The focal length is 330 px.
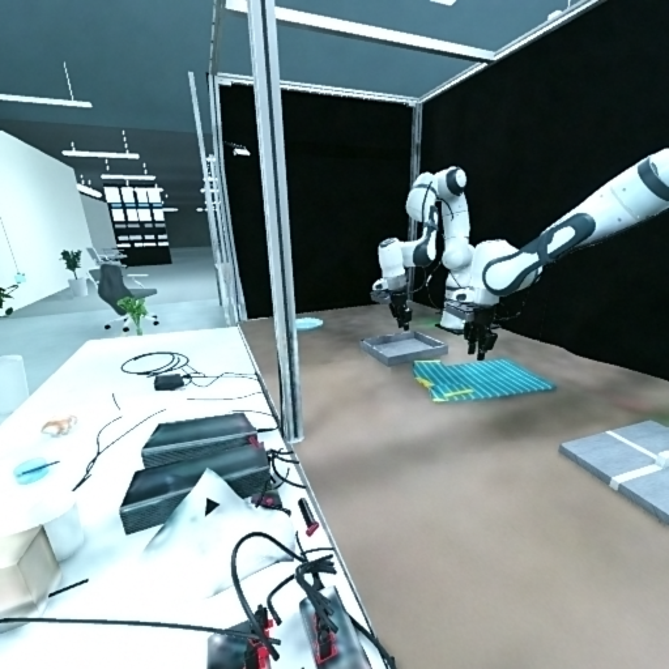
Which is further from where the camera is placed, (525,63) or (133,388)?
(525,63)

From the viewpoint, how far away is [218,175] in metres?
1.638

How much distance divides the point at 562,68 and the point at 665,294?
90.5 cm

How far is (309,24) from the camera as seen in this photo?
1.144 m

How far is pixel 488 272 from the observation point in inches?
33.01

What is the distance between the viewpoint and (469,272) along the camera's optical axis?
1544 millimetres

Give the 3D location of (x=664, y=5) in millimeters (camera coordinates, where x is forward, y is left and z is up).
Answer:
(950, -959, 955)

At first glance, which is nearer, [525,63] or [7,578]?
[7,578]

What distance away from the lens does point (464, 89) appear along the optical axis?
1.640m

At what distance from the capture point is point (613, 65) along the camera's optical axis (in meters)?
1.079

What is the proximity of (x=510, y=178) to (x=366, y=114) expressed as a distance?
0.914m

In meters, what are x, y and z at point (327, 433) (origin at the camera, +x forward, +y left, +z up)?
(0.839, 0.018, -0.253)

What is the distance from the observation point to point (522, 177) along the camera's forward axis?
1.424 m

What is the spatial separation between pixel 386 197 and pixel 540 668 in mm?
2088

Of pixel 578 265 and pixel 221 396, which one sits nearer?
pixel 221 396

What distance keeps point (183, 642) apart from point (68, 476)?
501mm

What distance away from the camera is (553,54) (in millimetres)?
1240

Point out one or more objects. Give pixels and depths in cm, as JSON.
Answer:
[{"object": "box", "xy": [409, 341], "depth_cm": 147.3}, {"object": "potted plant", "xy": [131, 311], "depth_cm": 217.9}, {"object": "black adapter", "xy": [175, 379], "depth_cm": 111.9}]
